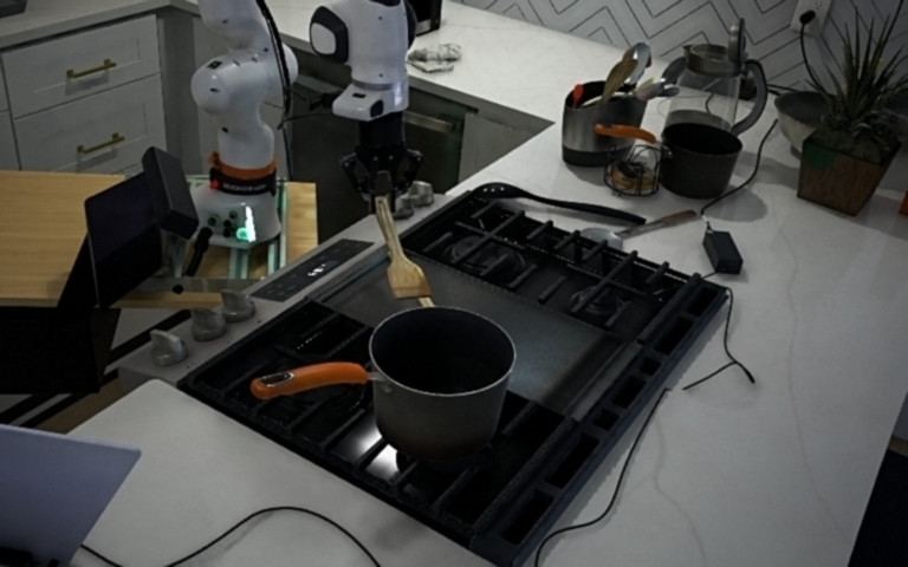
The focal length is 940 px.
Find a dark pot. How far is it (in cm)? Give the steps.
Location: (707, 163)
Edges: (668, 125), (668, 191)
Size in pixels = 191 − 125 = 66 px
Real size ≈ 14.9 cm
Distance = focal length × real size / size in pixels = 940 × 14.9 / 66 = 212.2 cm
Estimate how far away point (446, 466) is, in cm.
127.0
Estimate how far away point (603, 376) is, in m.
1.42
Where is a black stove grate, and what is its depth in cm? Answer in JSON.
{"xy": [436, 217], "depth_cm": 178.9}
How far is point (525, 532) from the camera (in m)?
1.17
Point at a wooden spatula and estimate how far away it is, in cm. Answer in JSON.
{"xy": [409, 286], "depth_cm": 138.9}
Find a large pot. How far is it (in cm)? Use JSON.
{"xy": [435, 414], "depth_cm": 116.1}
